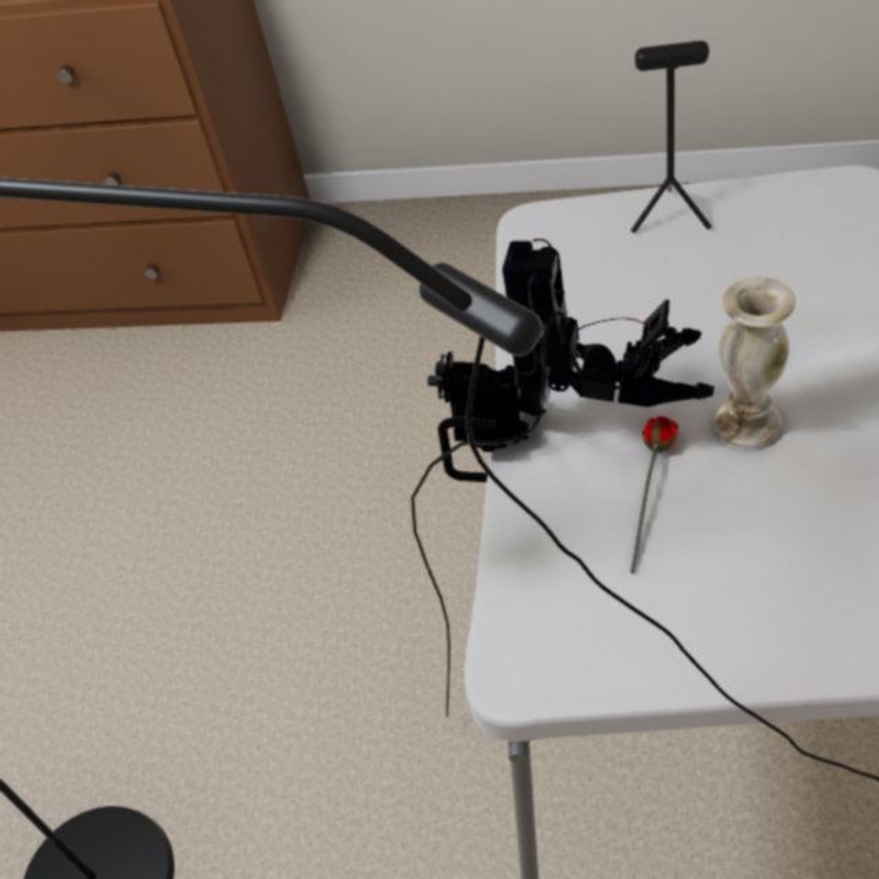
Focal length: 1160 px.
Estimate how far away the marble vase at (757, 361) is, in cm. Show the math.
Actual size ≈ 7.0 cm
Edges: (719, 359), (786, 364)
Size in pixels = √((786 - 719)² + (364 - 359)²) = 67 px
Distance from the camera = focal length · actual size / size in pixels = 1160 · 7.0 / 67 = 121.2 cm
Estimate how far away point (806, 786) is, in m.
1.863
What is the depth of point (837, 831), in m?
1.809
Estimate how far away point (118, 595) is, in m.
2.319
